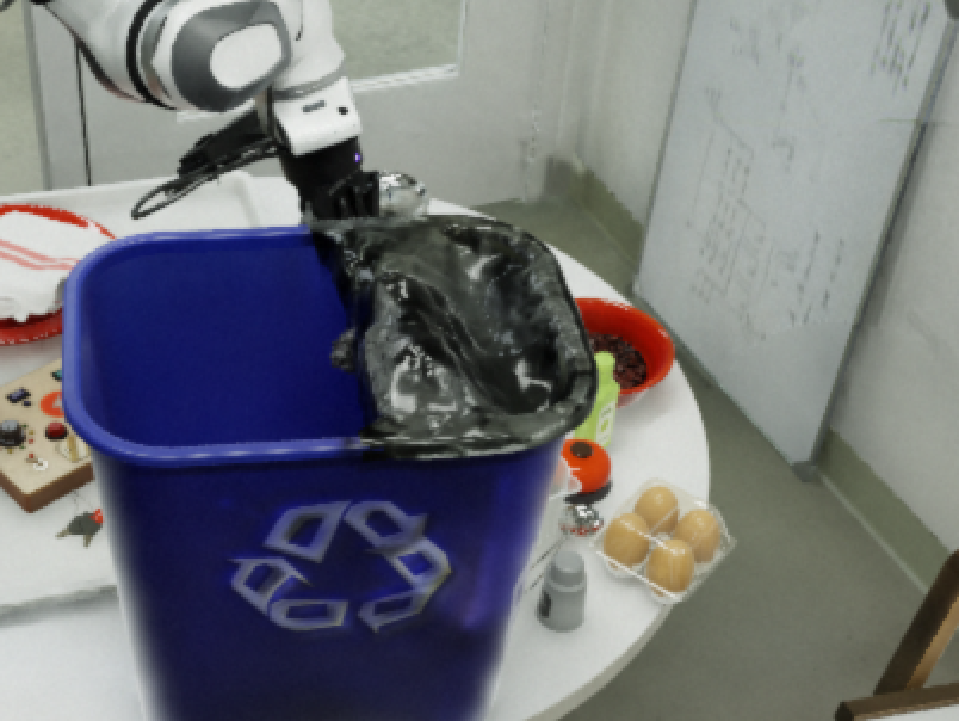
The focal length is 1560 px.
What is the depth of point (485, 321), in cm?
120.4
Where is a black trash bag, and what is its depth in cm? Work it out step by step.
Position in the image: (463, 337)
Edges: (331, 345), (581, 320)
Apparent span = √((581 - 331)² + (345 - 320)²) = 251 px
Physical span ≈ 18.5 cm
Distance = focal length × physical span / apparent span = 1560 × 18.5 / 251 = 115.0 cm
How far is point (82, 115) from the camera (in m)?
2.73
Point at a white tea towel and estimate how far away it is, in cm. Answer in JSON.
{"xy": [15, 278], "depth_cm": 168.6}
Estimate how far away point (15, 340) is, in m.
1.65
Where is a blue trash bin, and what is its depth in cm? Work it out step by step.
Position in the image: (244, 457)
Edges: (102, 511), (560, 455)
Apparent span = √((560 - 102)² + (511 - 455)²) = 461 px
Physical span ≈ 32.2 cm
Distance = focal length × physical span / apparent span = 1560 × 32.2 / 461 = 109.0 cm
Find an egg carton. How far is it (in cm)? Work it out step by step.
Position in the image: (647, 533)
Edges: (622, 503), (706, 577)
Apparent span = √((706 - 622)² + (577 - 503)²) = 112 px
Physical span ≈ 10.3 cm
Distance = focal length × physical span / apparent span = 1560 × 10.3 / 112 = 143.5 cm
